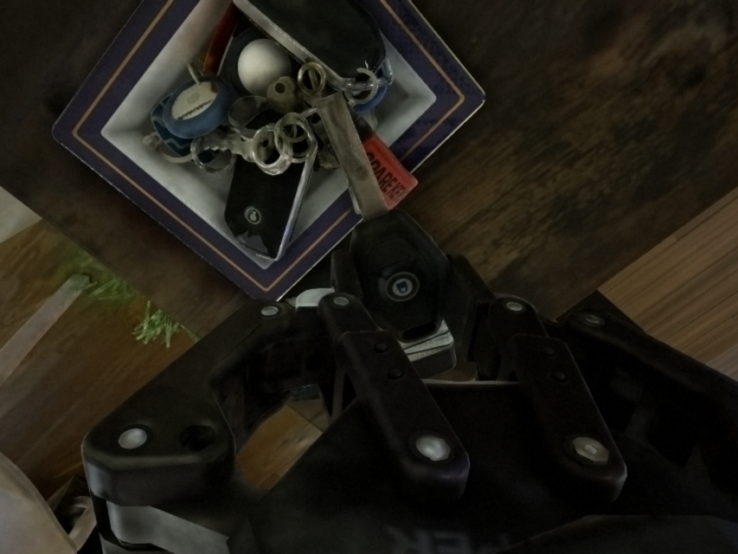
Q1. Pixel column 218, row 80 is how far from the camera? Tell me briefly.
A1. About 23.0 centimetres.

Q2. The dark red curved strip at column 222, row 41 is how far from the camera? Tell me briefly.
A2. About 22.1 centimetres.

Q3. The black car key at column 391, row 290 is how far from the camera? Tell me briefly.
A3. About 16.3 centimetres.

Q4. Pixel column 708, row 297 is how far from the camera? Tell me briefly.
A4. About 123.1 centimetres.

Q5. Pixel column 183, row 277 is how far from the camera? Tell me briefly.
A5. About 29.3 centimetres.

